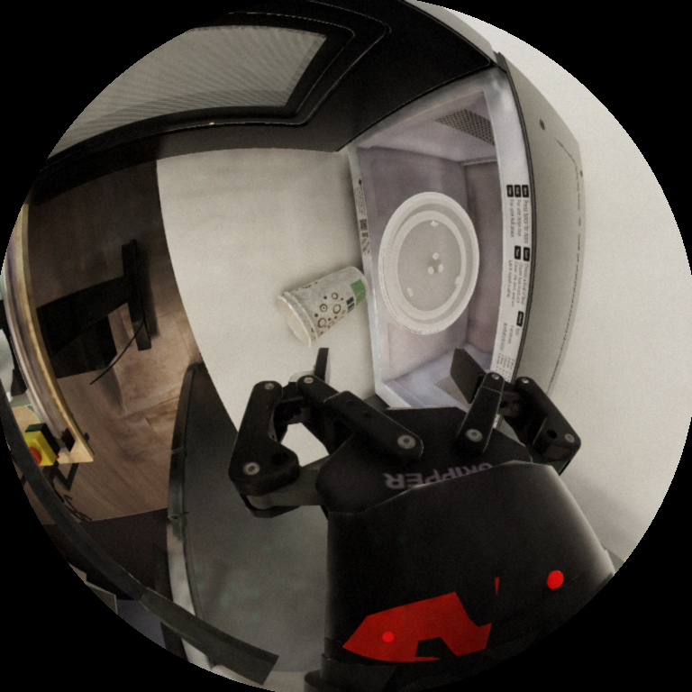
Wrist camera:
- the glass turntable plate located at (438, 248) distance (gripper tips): 0.316 meters
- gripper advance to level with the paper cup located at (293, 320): 0.219 meters
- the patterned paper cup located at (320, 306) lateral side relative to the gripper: left
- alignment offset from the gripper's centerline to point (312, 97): left 0.063 meters; up 0.231 meters
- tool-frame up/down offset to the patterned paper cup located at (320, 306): down 0.011 meters
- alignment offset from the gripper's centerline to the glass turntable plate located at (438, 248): right 0.137 meters; up 0.073 meters
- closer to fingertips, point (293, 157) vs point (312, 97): point (312, 97)
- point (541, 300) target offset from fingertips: right 0.149 meters; up 0.043 meters; forward 0.018 meters
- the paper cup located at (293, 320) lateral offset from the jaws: left 0.117 meters
